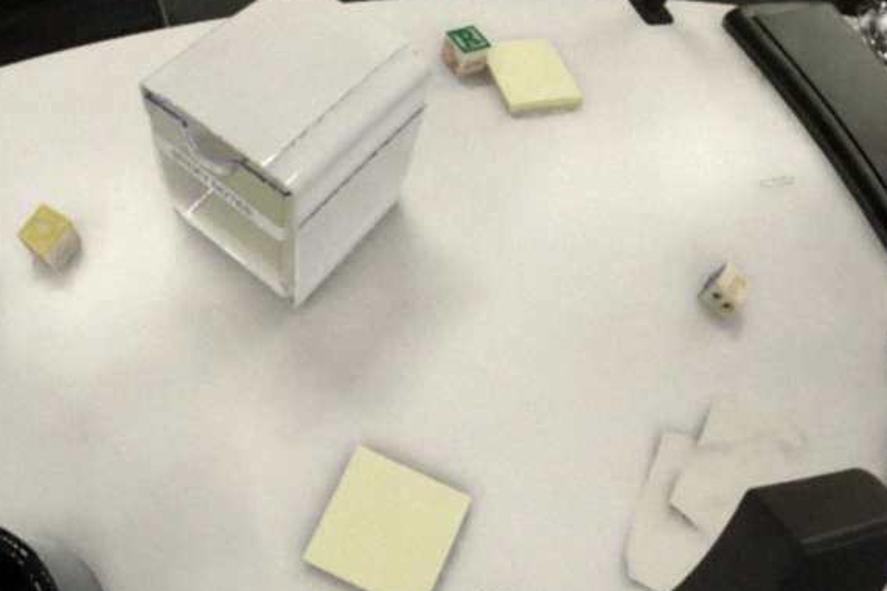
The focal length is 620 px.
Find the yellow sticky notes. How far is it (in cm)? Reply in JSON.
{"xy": [378, 523], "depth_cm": 35.1}
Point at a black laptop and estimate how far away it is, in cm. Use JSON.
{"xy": [839, 100], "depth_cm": 55.4}
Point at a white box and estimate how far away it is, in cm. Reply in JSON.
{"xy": [283, 112], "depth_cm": 30.0}
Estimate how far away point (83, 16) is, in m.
1.537
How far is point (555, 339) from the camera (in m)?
0.423
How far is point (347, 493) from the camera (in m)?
0.356
